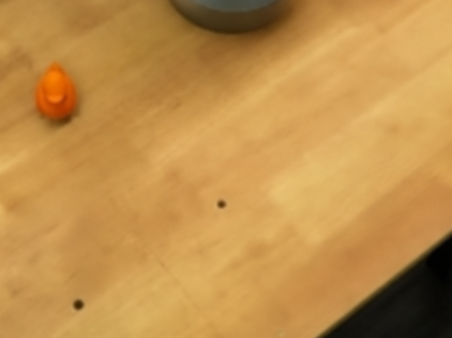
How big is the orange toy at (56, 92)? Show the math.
Physical size: about 4.1 cm
Opposite edges: (38, 111), (69, 79)
Apparent size = sqrt((69 - 38)^2 + (111 - 79)^2) = 45 px
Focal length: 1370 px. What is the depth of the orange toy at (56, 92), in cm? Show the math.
Distance from the camera = focal length * physical size / apparent size = 1370 * 4.1 / 45 = 124.8 cm
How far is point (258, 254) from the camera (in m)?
1.268
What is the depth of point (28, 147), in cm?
128.2
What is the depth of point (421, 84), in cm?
138.6
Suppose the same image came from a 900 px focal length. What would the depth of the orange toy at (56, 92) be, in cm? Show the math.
Distance from the camera = focal length * physical size / apparent size = 900 * 4.1 / 45 = 82.0 cm
